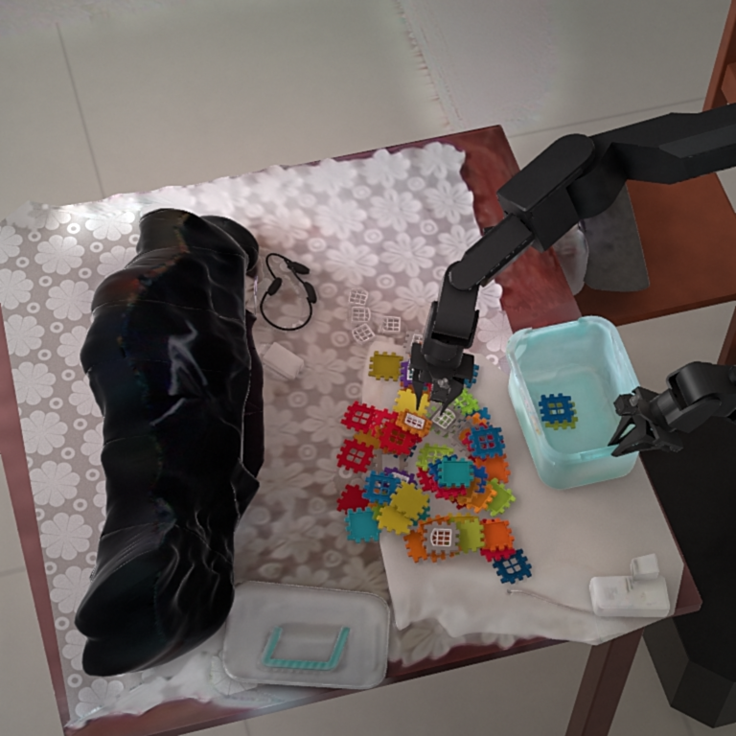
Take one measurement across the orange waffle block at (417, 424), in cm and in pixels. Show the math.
True size ~ 5.7 cm
Edges: (397, 416), (430, 429)
Apparent size = sqrt((430 - 397)**2 + (429 - 416)**2) = 35 px
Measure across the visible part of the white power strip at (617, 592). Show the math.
True size ~ 11.8 cm
Edges: (591, 598), (665, 583)
Apparent size = sqrt((665 - 591)**2 + (598 - 583)**2) = 76 px
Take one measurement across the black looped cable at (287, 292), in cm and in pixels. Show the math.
True size ~ 8.5 cm
Edges: (267, 290), (317, 296)
Apparent size = sqrt((317 - 267)**2 + (296 - 290)**2) = 50 px
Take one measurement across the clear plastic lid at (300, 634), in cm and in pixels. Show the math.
True size ~ 24.9 cm
Edges: (224, 630), (388, 640)
Apparent size = sqrt((388 - 224)**2 + (640 - 630)**2) = 164 px
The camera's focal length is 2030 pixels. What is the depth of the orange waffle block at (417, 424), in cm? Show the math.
Distance = focal length * true size / apparent size = 2030 * 5.7 / 35 = 330.6 cm
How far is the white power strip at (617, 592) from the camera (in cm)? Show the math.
Distance = focal length * true size / apparent size = 2030 * 11.8 / 76 = 315.2 cm
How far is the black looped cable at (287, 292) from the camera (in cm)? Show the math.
Distance = focal length * true size / apparent size = 2030 * 8.5 / 50 = 345.1 cm
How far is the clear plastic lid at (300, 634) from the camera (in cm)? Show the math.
Distance = focal length * true size / apparent size = 2030 * 24.9 / 164 = 308.2 cm
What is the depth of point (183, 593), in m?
2.997
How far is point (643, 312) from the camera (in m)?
3.812
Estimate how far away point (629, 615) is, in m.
3.130
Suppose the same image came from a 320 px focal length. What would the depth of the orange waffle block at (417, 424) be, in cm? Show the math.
Distance = focal length * true size / apparent size = 320 * 5.7 / 35 = 52.1 cm
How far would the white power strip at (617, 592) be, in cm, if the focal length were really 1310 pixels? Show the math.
Distance = focal length * true size / apparent size = 1310 * 11.8 / 76 = 203.4 cm
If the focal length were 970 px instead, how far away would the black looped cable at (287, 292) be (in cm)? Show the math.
Distance = focal length * true size / apparent size = 970 * 8.5 / 50 = 164.9 cm
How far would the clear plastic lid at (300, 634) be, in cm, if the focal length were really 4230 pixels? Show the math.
Distance = focal length * true size / apparent size = 4230 * 24.9 / 164 = 642.2 cm
